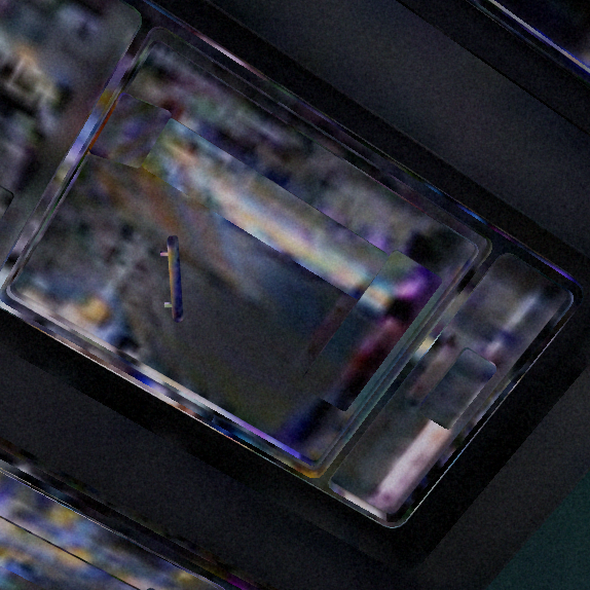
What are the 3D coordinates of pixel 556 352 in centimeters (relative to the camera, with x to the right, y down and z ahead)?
(6.1, 1.3, 16.9)

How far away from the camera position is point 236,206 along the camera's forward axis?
15.3 cm

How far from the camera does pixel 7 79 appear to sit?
0.143 metres

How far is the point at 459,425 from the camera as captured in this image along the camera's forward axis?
171 mm

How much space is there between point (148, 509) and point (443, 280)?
0.285 ft

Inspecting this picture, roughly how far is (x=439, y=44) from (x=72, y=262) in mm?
91

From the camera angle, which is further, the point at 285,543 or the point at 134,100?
the point at 285,543

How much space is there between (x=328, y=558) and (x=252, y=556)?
0.018 m

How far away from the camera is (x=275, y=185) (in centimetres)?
15.1

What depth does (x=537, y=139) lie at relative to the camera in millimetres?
142

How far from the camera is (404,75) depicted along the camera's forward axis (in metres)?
0.138

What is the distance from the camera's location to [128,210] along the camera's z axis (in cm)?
15.4

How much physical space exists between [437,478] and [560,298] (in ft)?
0.167

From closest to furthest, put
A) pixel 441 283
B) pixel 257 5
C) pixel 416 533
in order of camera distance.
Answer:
pixel 257 5 < pixel 441 283 < pixel 416 533

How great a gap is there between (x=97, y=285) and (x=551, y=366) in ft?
0.348

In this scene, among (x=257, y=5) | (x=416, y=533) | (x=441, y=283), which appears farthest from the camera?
(x=416, y=533)

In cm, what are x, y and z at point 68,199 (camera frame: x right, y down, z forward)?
(-4.9, -2.1, 15.4)

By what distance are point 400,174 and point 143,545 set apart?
0.356 feet

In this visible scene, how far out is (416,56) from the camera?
136 millimetres

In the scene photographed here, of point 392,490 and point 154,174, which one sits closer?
point 154,174

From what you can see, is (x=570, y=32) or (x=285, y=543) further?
(x=285, y=543)

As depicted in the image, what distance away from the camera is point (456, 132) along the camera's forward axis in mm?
142

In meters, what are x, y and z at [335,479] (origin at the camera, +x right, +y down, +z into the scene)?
(0.010, 0.043, 0.177)
